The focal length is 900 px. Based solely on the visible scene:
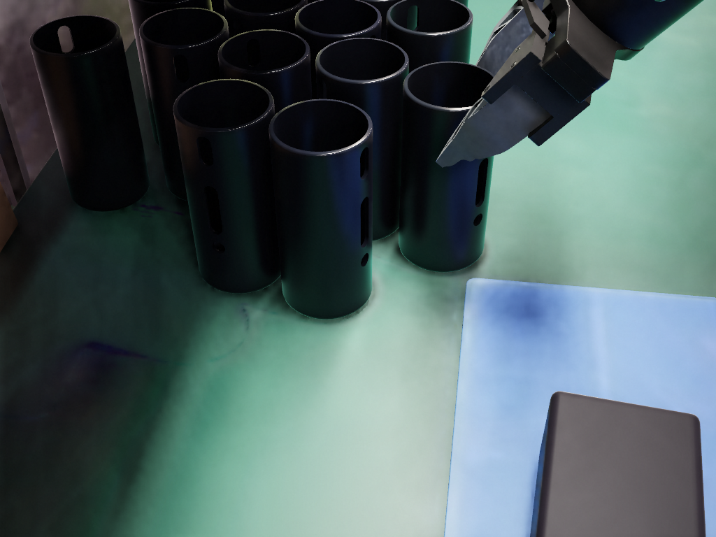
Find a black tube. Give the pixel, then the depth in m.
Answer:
(337, 208), 0.454 m

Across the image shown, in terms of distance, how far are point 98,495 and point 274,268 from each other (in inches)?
6.42

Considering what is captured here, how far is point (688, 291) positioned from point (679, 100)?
219 mm

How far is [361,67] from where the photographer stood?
1.746 ft

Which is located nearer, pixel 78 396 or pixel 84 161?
pixel 78 396

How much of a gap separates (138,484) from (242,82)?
0.214 meters

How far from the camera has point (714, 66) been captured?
0.720 m

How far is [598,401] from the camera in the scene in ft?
1.299

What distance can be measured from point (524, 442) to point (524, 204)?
0.640 ft

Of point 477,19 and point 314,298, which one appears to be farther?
point 477,19

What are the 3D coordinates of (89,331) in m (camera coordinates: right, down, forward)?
(-0.149, 0.035, 0.501)

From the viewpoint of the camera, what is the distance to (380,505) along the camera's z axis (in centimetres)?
41.5

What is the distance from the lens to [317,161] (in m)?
0.434

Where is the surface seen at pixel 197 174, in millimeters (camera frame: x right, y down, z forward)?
(-84, -49, 471)

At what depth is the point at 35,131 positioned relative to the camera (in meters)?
0.615

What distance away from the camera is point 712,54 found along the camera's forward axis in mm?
734

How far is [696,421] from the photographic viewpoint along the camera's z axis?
38.8 centimetres

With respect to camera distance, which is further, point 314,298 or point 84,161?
point 84,161
